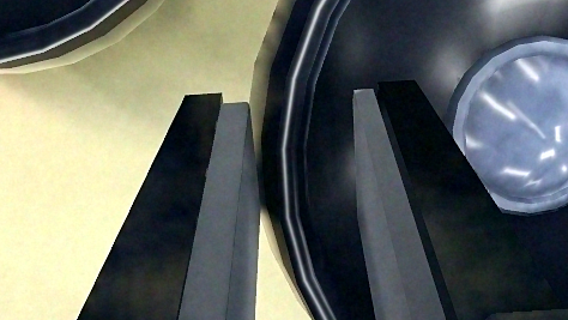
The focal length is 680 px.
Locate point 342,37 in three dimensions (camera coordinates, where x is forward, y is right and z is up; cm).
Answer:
(8.1, 0.7, 1.4)

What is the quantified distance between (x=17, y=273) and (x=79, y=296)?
14mm

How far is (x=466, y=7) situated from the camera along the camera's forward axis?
0.09m

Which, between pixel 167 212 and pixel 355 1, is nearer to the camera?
pixel 167 212

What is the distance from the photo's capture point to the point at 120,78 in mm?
143

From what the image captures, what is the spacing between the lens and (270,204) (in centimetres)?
7.5

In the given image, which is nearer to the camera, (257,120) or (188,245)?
(188,245)

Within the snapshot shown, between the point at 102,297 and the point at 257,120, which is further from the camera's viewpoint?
the point at 257,120

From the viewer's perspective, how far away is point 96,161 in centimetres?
14.6

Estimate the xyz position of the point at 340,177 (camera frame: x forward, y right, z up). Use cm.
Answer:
(8.6, 0.7, -0.2)

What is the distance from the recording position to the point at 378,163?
5.7cm

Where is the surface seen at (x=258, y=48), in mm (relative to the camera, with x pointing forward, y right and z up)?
(143, -5, 23)

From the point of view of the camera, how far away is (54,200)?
0.15 meters

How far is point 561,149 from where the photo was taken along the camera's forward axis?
9.0 centimetres

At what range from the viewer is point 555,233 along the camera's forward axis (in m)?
0.10

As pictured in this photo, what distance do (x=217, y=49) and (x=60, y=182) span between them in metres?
0.04

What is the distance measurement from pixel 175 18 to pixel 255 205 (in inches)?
3.09

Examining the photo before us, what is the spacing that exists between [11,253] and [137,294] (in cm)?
11.6

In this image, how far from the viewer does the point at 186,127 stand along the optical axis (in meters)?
0.07

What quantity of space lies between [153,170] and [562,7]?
0.06 m

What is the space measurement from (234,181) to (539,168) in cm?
5.1
